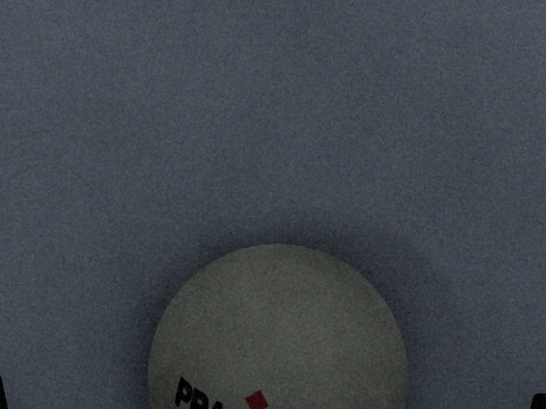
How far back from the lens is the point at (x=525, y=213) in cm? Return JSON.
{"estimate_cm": 14.1}
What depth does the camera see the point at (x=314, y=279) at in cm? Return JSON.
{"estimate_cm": 11.0}
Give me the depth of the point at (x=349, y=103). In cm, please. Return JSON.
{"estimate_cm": 14.0}
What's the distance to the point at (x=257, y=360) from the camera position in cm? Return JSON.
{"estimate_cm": 10.3}
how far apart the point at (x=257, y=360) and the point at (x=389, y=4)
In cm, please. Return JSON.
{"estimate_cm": 7.1}
